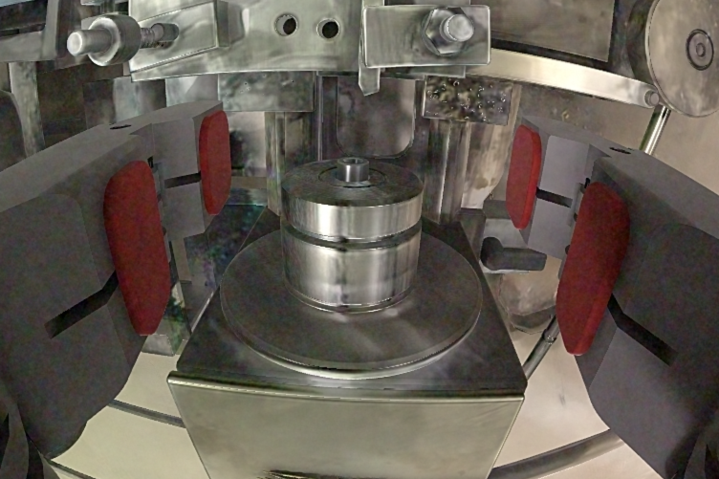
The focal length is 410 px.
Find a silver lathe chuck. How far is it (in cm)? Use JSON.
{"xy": [365, 245], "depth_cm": 17.5}
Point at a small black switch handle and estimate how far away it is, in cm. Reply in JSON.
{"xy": [490, 257], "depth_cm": 48.6}
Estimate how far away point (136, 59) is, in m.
0.162
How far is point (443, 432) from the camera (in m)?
0.166
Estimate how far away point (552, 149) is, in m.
0.100
